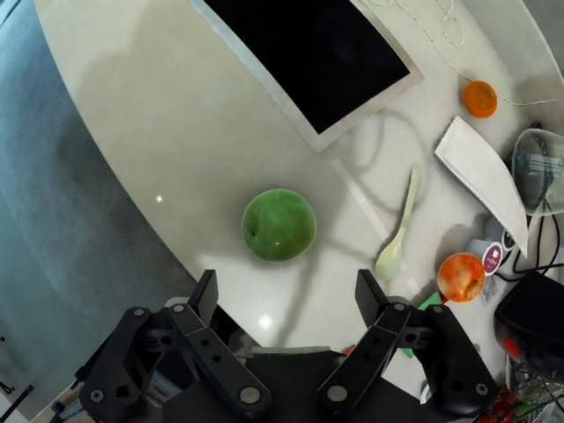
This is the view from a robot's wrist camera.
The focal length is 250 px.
<question>The pale spoon at pixel 392,250 is how far from the camera? (in centimetres)</question>
<answer>29.0 cm.</answer>
<question>Pick the farther one: the folded white paper at pixel 489,183 or the green apple at pixel 273,233.</question>
<answer>The folded white paper.</answer>
<question>How distant is the pale spoon at pixel 392,250 from the folded white paper at pixel 489,183? (in centimetres)</question>
<answer>16.8 cm.</answer>
